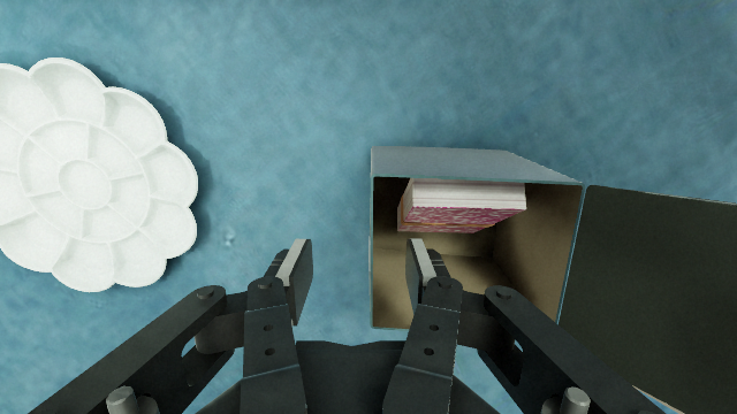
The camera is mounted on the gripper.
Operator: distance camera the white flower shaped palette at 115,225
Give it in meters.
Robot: 0.270
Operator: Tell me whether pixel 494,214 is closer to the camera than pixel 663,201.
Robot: No
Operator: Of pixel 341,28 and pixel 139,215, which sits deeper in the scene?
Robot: pixel 139,215
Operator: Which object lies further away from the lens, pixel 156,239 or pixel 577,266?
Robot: pixel 156,239
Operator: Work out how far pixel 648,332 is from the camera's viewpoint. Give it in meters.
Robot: 0.145
